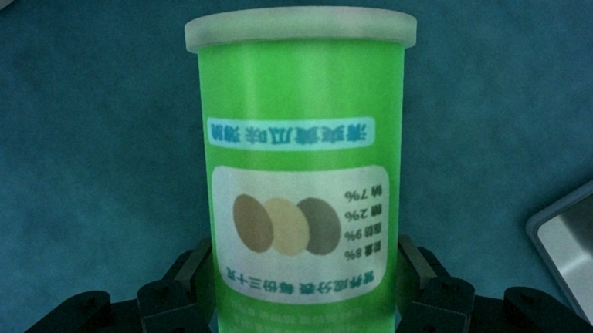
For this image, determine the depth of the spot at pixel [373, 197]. About 4 inches.
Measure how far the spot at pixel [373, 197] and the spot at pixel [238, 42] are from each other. About 2 inches, straight-line.
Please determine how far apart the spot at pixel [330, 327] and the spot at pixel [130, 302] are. Just about 2 inches.
